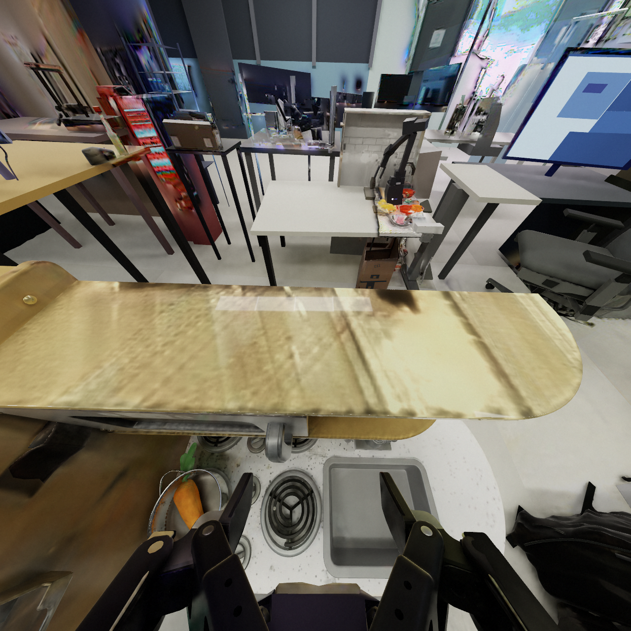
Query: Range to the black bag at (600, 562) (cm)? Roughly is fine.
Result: 58 centimetres
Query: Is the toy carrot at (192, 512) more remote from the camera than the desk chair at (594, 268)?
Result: no
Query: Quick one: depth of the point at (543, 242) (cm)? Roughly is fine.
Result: 118 centimetres
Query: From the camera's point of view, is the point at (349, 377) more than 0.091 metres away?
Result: yes
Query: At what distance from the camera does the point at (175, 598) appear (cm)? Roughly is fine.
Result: 7 centimetres
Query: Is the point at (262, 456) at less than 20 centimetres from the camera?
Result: no
